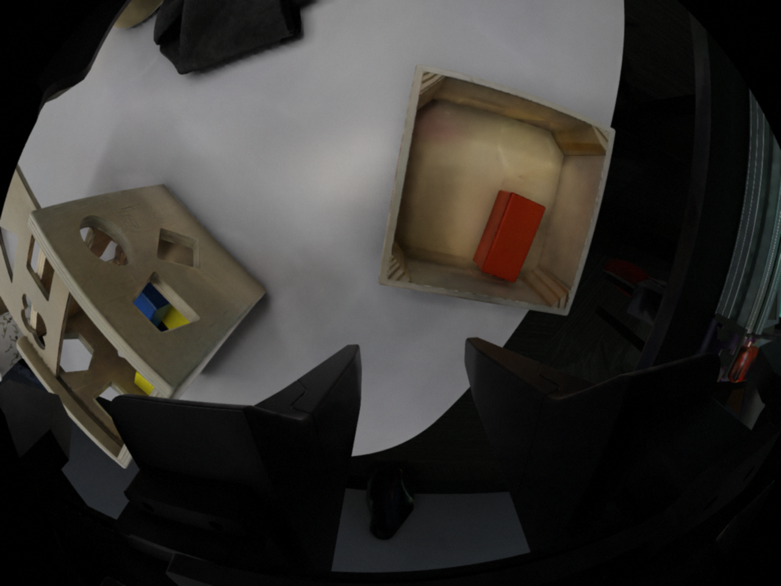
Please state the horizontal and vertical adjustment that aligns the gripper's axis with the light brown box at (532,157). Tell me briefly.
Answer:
Move the gripper 102 millimetres right and 88 millimetres up.
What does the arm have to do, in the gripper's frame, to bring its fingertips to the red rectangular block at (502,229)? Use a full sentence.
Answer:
The three-part move needed to put the fingertips on the red rectangular block at (502,229) is 70 millimetres right, 33 millimetres up and 110 millimetres forward.
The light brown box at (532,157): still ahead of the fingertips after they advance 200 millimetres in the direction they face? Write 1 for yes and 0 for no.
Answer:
0
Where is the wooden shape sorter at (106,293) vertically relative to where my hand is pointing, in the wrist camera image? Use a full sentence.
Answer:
The TCP, moving up or down in the tool frame to center on the wooden shape sorter at (106,293), needs to go 17 millimetres up.
